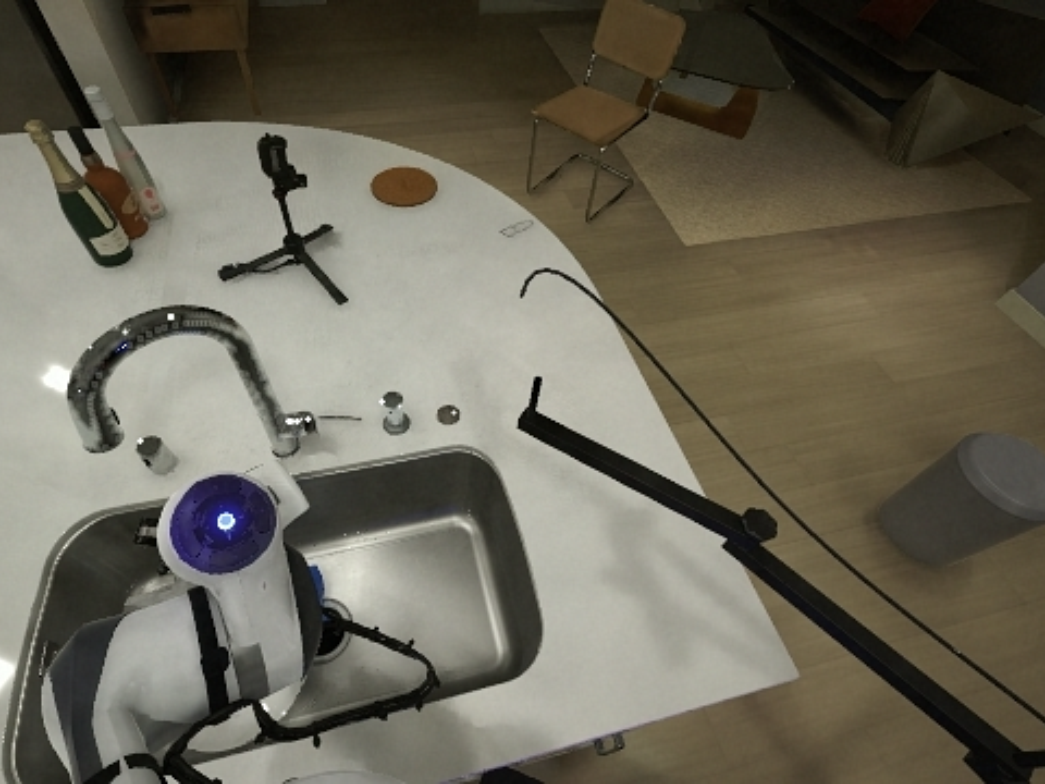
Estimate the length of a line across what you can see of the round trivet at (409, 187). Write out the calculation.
Actual size ≈ 18.0 cm
Endpoints: (370, 187), (437, 187)
Size in the image = 437 - 370 = 67 px
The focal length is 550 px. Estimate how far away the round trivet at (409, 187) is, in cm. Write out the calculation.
Depth = focal length * actual size / size in the image = 550 * 18.0 / 67 = 147.8 cm
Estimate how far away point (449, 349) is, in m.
1.174
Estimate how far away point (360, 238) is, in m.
1.384
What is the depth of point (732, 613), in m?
0.868
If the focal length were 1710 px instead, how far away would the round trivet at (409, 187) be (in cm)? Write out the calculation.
Depth = focal length * actual size / size in the image = 1710 * 18.0 / 67 = 459.4 cm
